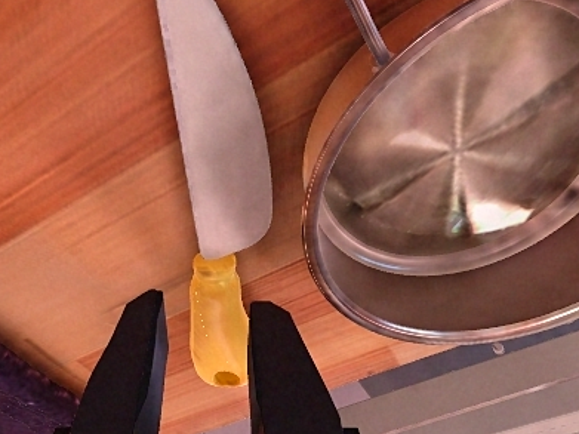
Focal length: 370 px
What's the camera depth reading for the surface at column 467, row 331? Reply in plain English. The surface at column 467, row 331 sits 122 millimeters from the camera.
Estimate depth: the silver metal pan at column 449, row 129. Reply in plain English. Measured from the camera, the silver metal pan at column 449, row 129 is 112 millimeters away.
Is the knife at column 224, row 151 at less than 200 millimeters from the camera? yep
